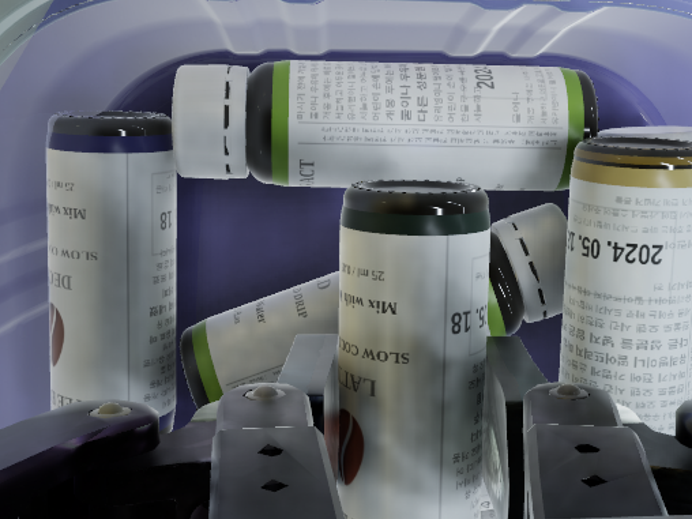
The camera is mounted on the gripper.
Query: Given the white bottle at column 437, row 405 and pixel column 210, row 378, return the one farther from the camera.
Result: Pixel column 210, row 378
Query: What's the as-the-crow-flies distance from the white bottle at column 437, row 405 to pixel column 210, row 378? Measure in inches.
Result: Approximately 2.1 in
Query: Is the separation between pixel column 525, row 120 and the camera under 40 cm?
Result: Yes
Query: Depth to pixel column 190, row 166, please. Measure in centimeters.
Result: Approximately 19.0 cm
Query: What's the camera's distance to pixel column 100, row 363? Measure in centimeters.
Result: Approximately 19.2 cm
